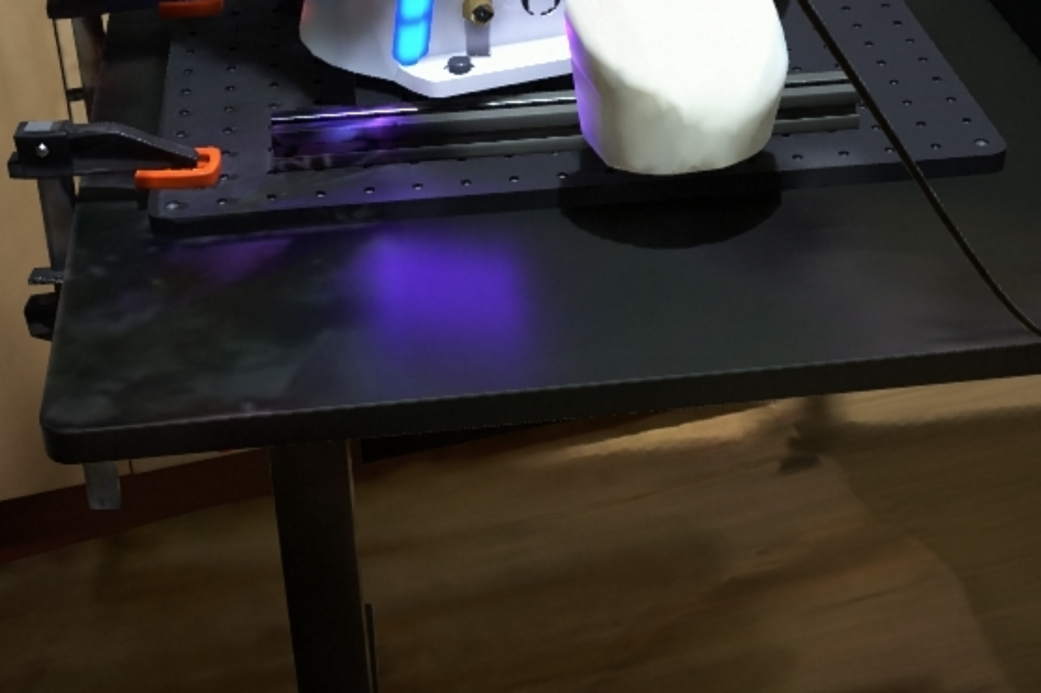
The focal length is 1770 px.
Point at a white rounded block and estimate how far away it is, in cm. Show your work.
Location: (697, 100)
Opposite edges: (571, 63), (782, 31)
Size in the image = sqrt((782 - 571)**2 + (63 - 31)**2) = 213 px
Actual size ~ 10.6 cm
Distance = focal length * actual size / size in the image = 1770 * 10.6 / 213 = 88.1 cm
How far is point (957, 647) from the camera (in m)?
1.700
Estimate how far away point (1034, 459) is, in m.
1.939
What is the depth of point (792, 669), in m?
1.681
